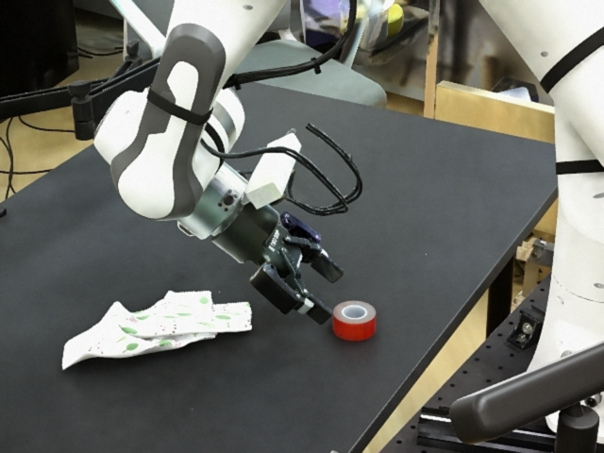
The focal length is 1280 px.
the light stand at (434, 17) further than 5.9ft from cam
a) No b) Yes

b)

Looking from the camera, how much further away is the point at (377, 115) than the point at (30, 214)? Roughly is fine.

1ft.

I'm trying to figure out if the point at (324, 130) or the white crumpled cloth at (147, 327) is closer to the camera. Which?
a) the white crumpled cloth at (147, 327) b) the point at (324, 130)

a)

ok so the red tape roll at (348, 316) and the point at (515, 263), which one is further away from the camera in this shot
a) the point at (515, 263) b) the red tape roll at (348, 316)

a)

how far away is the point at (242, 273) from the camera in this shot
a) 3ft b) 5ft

b)

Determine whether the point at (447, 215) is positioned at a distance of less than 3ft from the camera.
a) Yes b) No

b)

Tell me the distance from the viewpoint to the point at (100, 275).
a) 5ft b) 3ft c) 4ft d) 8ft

a)

